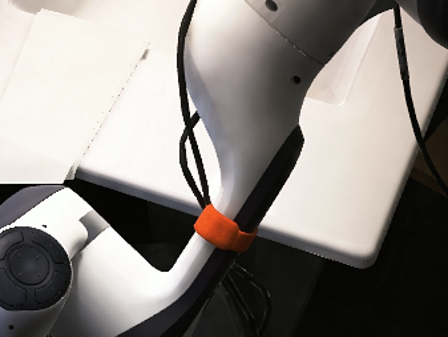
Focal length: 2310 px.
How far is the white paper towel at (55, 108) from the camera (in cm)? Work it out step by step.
Actual size ≈ 10.2 cm
Opposite edges: (6, 88), (100, 127)
Size in the image = √((100 - 6)² + (127 - 88)²) = 102 px
Distance from the camera = focal length × actual size / size in the image = 2310 × 10.2 / 102 = 231.0 cm
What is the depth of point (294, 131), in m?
1.791
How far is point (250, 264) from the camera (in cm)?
295.8
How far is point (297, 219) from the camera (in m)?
2.151
